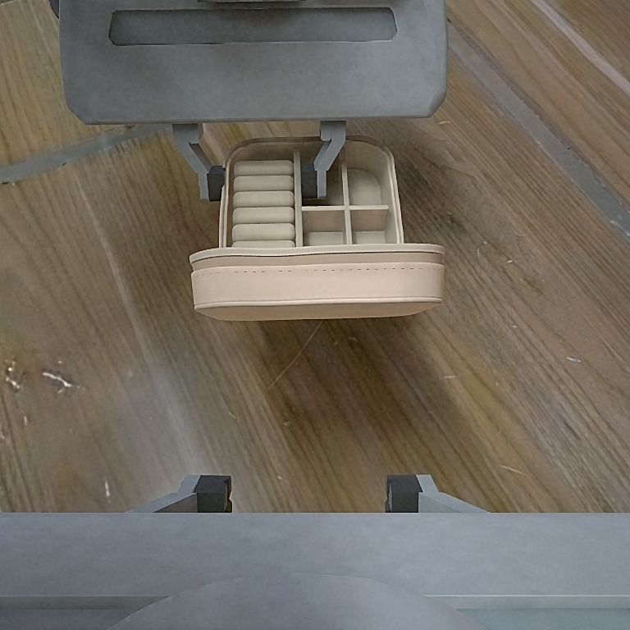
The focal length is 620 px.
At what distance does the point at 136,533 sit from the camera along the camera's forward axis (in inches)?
5.63

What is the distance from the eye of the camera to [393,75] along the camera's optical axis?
0.32 metres

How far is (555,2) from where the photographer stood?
585 millimetres

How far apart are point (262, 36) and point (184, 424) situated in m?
0.23

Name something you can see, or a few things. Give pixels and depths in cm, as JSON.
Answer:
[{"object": "beige jewelry box", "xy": [253, 267], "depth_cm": 22.6}]

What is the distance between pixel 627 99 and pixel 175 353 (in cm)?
42.9

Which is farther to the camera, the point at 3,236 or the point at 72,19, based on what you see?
the point at 3,236

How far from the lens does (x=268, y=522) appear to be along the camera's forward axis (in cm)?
14.8

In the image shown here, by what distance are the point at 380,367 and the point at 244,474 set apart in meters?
0.11

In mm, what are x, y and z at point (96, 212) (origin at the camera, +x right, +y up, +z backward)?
(-166, 77, -468)

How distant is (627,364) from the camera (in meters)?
0.41

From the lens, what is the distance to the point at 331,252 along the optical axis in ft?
0.74

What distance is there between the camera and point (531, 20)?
1.882 feet

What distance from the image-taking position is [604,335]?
0.41m

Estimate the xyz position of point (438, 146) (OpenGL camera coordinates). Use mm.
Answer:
(100, 136, -498)

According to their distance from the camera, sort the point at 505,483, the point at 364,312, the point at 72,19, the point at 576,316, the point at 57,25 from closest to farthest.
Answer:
the point at 364,312, the point at 72,19, the point at 505,483, the point at 576,316, the point at 57,25

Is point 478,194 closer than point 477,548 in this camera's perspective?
No

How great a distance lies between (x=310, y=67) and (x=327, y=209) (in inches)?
2.99
